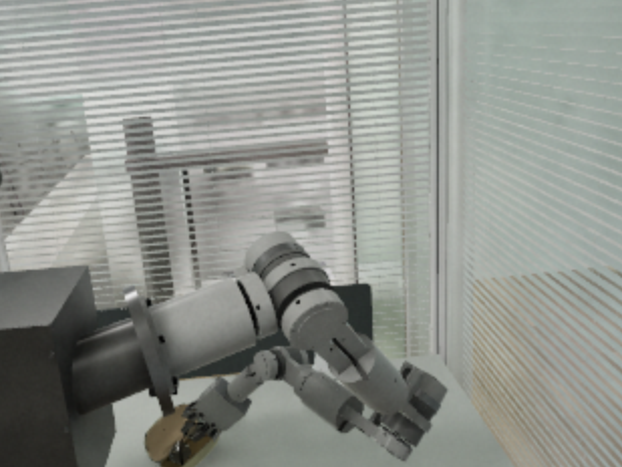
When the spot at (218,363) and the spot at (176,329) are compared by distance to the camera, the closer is the spot at (176,329).
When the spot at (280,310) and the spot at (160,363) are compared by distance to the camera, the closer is the spot at (160,363).
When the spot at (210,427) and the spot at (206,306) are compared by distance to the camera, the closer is the spot at (206,306).
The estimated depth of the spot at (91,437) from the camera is 728 mm.
